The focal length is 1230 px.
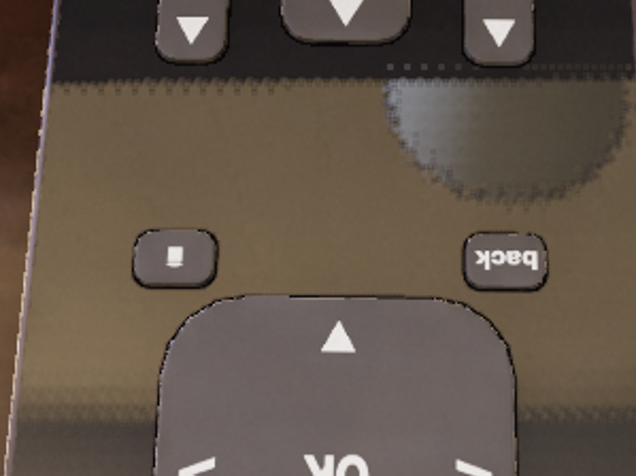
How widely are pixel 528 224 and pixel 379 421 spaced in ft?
0.073

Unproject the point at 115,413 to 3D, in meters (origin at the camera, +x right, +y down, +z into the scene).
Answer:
(-0.017, 0.015, 0.105)

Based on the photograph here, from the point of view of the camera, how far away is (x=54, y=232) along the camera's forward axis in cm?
11.1

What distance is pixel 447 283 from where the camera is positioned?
0.352 ft

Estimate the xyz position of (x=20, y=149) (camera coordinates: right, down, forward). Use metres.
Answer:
(-0.043, -0.013, 0.182)

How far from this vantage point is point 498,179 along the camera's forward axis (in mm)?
110

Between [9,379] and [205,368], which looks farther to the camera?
[9,379]

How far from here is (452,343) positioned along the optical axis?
10.5 centimetres

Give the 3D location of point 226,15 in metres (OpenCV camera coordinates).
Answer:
(-0.009, -0.021, 0.117)

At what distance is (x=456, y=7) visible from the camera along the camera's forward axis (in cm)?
11.6

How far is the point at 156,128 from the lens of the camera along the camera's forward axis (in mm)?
114

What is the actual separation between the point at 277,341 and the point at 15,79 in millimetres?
95

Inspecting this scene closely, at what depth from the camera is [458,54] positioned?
0.115 metres

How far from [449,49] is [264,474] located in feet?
0.140

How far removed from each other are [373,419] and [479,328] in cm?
1.2

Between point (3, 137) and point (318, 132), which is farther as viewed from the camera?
point (3, 137)

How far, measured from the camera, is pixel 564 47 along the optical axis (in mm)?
114

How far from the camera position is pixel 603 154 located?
11.1 cm

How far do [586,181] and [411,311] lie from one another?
20 millimetres

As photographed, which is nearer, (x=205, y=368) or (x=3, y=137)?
(x=205, y=368)

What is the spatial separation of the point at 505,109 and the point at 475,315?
0.066 feet
